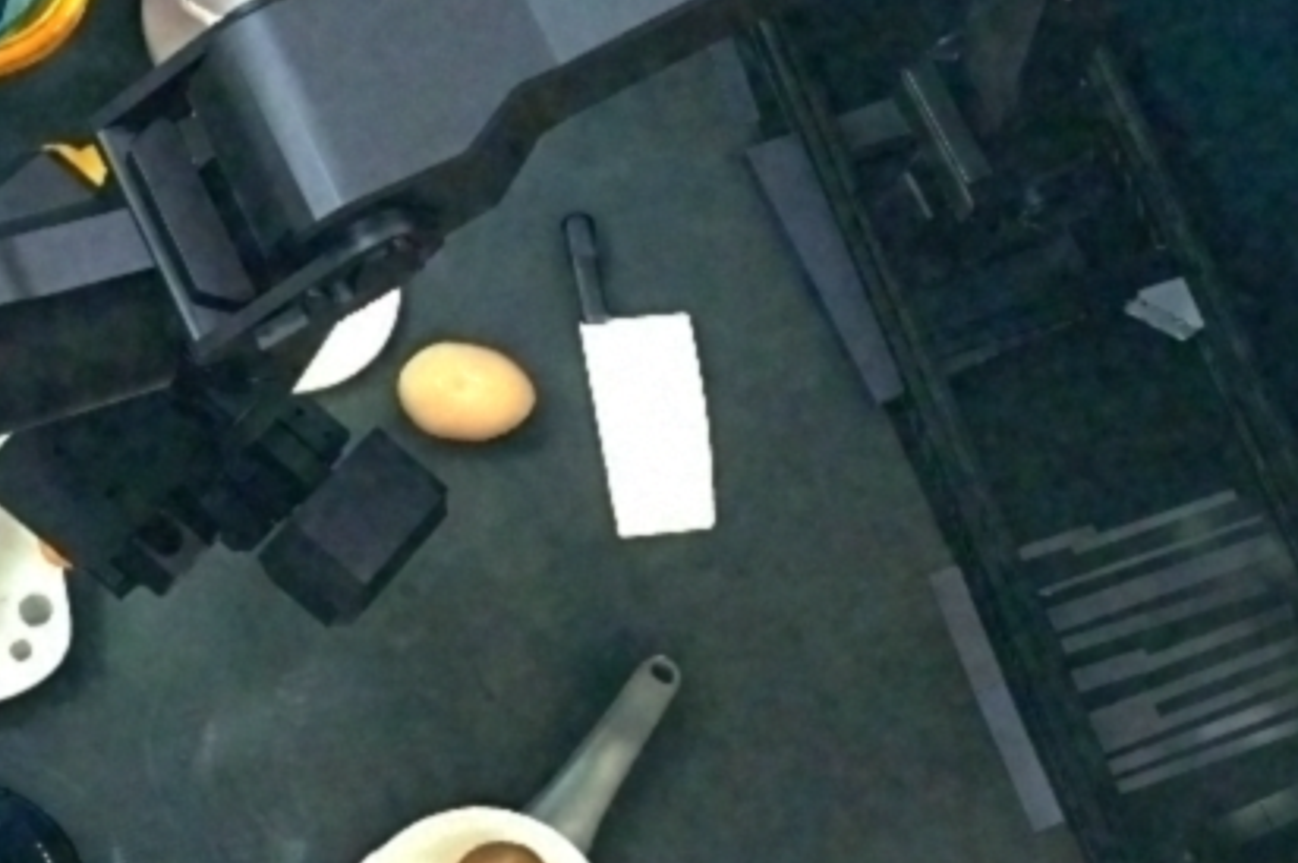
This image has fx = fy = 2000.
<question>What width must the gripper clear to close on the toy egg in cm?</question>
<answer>5.7 centimetres</answer>
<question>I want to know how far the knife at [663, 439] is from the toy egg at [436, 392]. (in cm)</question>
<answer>11.4 centimetres</answer>
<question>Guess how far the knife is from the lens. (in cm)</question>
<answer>91.8 centimetres</answer>
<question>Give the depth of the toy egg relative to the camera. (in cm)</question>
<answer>85.9 centimetres</answer>
